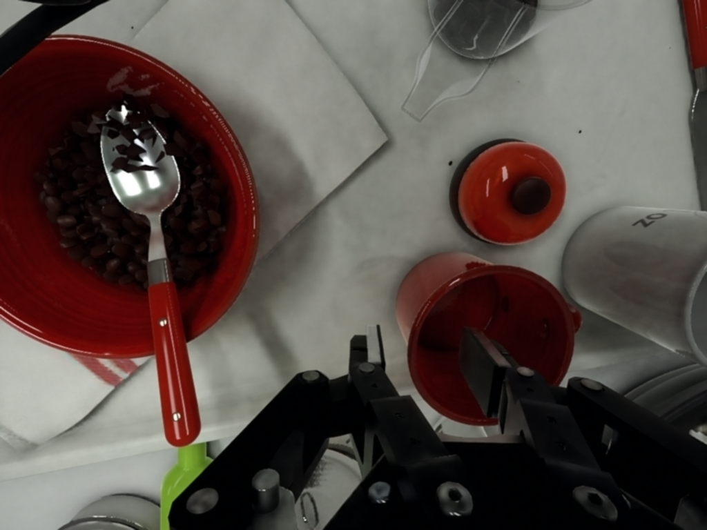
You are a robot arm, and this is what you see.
Query: the move, not forward, that aims the claw at the orange round timer seen at <527, 186>? Use a full sentence.
Result: Pointing the fingers straight at the orange round timer seen at <527, 186> calls for a shift of 0.069 metres right and 0.072 metres up.
Query: The distance from the gripper fingertips to the red handled spoon seen at <175, 393> is what? Use a full sentence.
Result: Measured at the fingertips, my distance to the red handled spoon seen at <175, 393> is 0.127 metres.
Query: Could you work out how far sideways the hand has to go to line up with point <118, 52>? Use a full sentence.
Result: Relative to the jaws, the side-to-side position of point <118, 52> is 0.142 metres left.
Query: Euclidean distance, fingertips → the dark beans seen at <188, 216>? Use a full sentence.
Result: The gap between the jaw tips and the dark beans seen at <188, 216> is about 0.169 metres.
